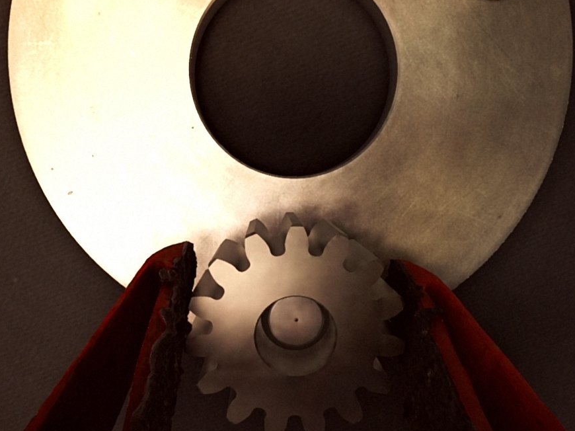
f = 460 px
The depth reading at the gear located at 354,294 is 85 millimeters.
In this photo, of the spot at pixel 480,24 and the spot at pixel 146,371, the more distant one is the spot at pixel 480,24.
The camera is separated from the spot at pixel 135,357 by 82 millimeters.
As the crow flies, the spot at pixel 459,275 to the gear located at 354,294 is 47 millimeters.
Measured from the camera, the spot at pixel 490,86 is 116 millimeters away.
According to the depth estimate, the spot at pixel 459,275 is 120 millimeters from the camera.
